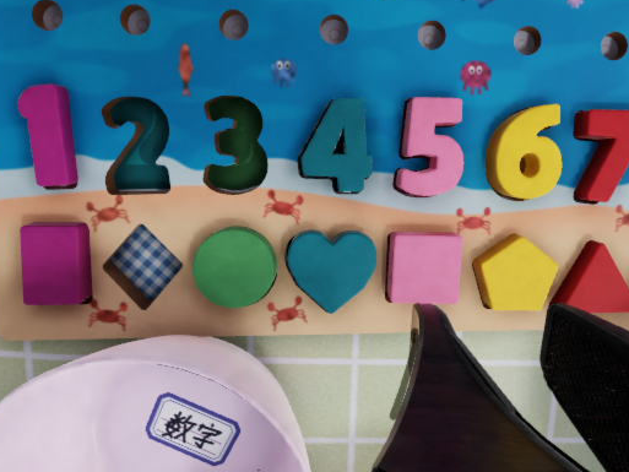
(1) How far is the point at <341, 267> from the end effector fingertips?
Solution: 6.5 centimeters
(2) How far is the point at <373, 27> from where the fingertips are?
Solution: 11.9 centimeters
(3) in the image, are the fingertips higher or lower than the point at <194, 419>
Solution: higher
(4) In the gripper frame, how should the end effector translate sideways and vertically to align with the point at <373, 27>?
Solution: left by 2.7 centimeters, then up by 9.1 centimeters
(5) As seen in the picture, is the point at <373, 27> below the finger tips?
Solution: no
